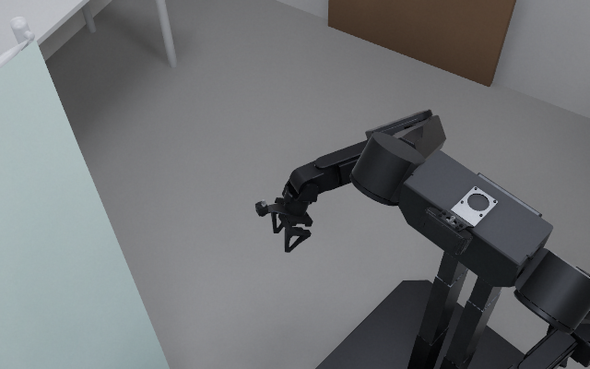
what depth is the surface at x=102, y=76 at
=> I'd say 11.3 ft.
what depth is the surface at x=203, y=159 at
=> I'd say 10.3 ft.
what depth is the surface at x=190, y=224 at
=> I'd say 9.7 ft.
